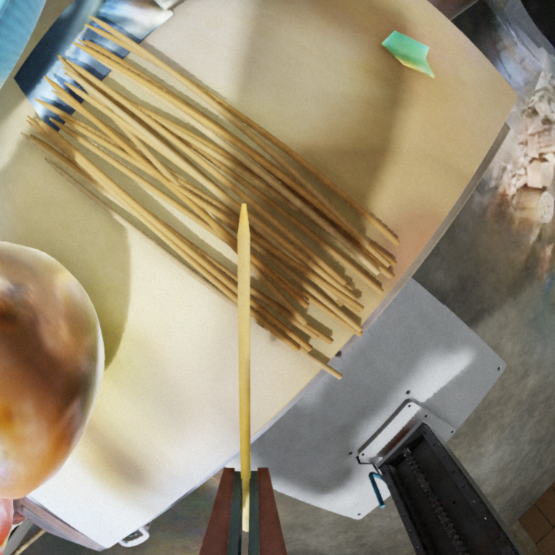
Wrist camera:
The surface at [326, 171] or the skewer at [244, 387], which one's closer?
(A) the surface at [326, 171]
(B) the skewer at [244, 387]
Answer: (B)
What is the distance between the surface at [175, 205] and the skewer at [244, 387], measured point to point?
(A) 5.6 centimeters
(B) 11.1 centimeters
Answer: (B)
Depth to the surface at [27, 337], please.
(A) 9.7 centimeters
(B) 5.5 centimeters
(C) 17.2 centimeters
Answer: (A)
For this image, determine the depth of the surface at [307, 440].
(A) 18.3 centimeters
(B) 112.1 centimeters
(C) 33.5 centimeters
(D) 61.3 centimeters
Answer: (D)
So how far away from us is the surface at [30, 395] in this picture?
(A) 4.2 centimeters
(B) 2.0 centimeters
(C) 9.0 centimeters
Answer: (C)
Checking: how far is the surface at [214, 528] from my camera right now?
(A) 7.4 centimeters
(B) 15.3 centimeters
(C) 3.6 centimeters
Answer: (A)
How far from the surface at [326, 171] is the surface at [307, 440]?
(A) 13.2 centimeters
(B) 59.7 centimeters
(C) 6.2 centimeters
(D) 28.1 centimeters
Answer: (B)
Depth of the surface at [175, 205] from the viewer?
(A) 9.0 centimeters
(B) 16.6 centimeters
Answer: (B)
